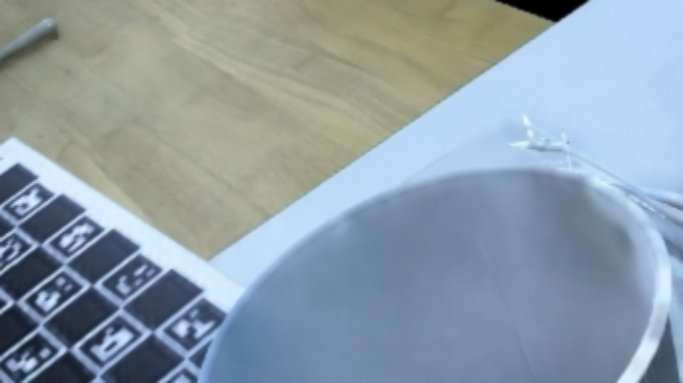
> For this photo, is the surface at (x=292, y=290) or the spoon seen at (x=46, y=24) closer to the camera?
1) the surface at (x=292, y=290)
2) the spoon seen at (x=46, y=24)
1
> Along the viewing direction, how far away is the surface at (x=134, y=86)?
1) 81.9 centimeters
2) 307.4 centimeters
3) 158.7 centimeters
1
> Tell me whether the surface at (x=418, y=168) is closer to the camera than the surface at (x=68, y=24).
1) Yes
2) No
1
> Would the surface at (x=466, y=228) be more than 55 centimeters from the camera in this shot?
1) Yes
2) No
2
